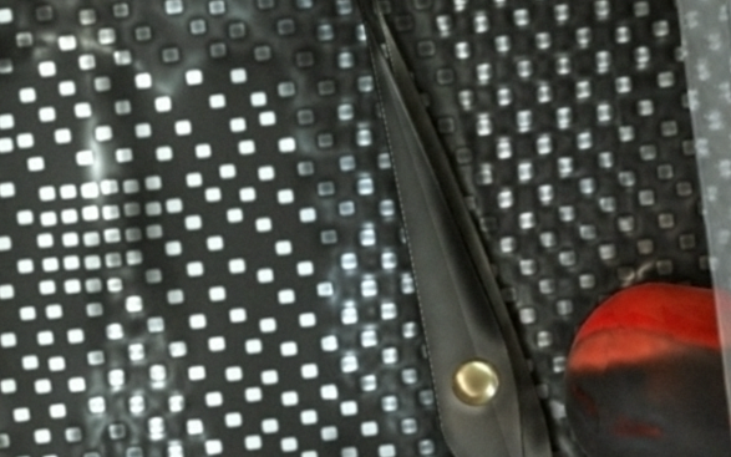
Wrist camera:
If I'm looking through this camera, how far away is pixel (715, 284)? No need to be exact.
27 centimetres
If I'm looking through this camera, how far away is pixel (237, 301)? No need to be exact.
34 centimetres
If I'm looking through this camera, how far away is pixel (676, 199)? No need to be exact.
34 centimetres
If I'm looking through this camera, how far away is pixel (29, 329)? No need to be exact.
34 centimetres
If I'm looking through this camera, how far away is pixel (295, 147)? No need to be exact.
34 centimetres
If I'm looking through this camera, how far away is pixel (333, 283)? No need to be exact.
34 centimetres
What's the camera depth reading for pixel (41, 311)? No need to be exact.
34 centimetres
